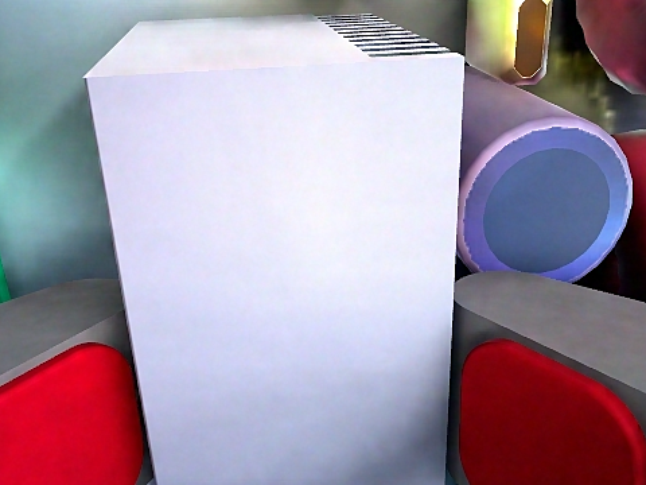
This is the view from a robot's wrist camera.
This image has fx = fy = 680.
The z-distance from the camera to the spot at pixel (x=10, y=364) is 10 centimeters.
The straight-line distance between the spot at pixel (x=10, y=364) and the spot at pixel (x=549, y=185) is 9 centimeters.
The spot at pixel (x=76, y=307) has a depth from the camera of 11 centimeters.
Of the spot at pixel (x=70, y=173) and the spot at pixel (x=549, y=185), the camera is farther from the spot at pixel (x=70, y=173).
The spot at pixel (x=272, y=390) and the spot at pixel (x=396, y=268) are 3 centimeters apart.
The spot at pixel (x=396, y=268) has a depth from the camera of 10 centimeters.
